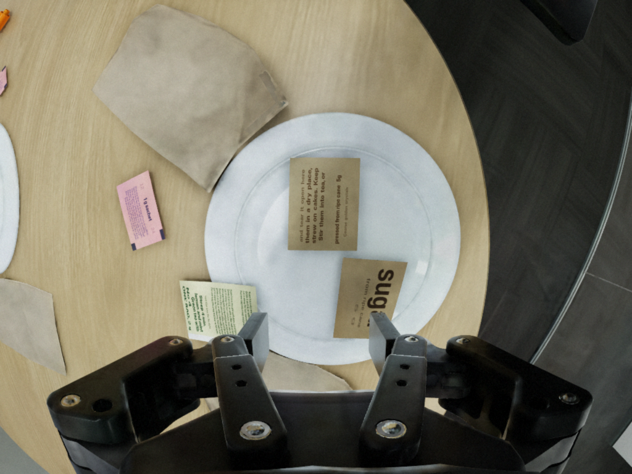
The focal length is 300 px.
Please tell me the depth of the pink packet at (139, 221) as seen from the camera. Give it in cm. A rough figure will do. roughly 21 centimetres
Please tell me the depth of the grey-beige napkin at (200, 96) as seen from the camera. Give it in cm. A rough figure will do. roughly 19 centimetres
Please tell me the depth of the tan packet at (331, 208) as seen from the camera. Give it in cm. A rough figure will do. roughly 19 centimetres
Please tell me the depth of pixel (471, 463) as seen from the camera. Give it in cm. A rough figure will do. roughly 4 centimetres
